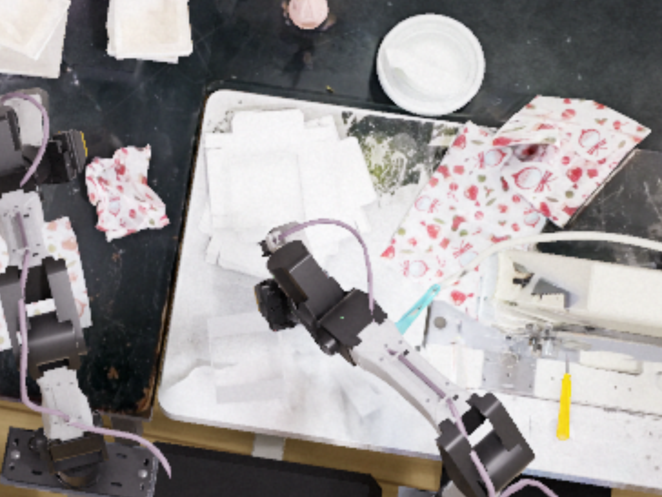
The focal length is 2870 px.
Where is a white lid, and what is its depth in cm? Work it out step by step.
Location: (448, 64)
Endpoints: (376, 65), (483, 65)
Apparent span = 483 - 376 = 107 px
Actual span ≈ 15.2 cm
Depth = focal length * actual span / apparent span = 2870 * 15.2 / 107 = 407.7 cm
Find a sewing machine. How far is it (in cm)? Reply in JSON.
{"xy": [655, 312], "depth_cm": 371.3}
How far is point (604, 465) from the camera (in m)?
3.907
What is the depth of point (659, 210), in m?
4.007
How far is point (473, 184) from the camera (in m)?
4.022
